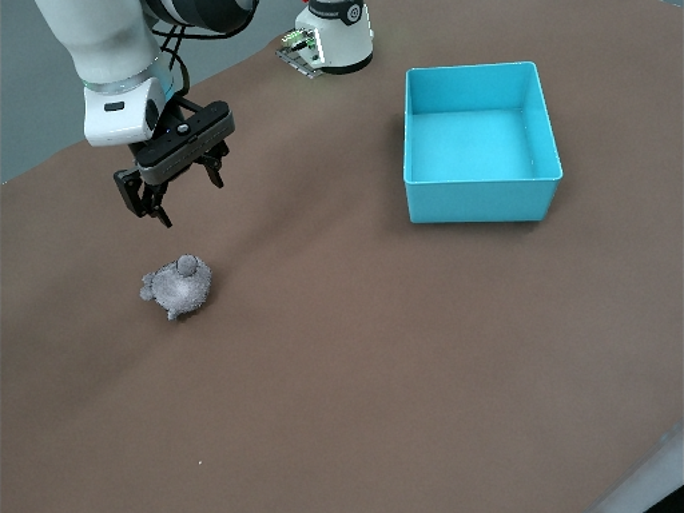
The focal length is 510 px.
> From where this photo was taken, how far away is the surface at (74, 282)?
Approximately 91 centimeters
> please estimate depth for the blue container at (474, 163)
Approximately 96 centimeters
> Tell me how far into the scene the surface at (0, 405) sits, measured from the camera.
Approximately 77 centimeters
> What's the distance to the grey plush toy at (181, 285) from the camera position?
Approximately 79 centimeters
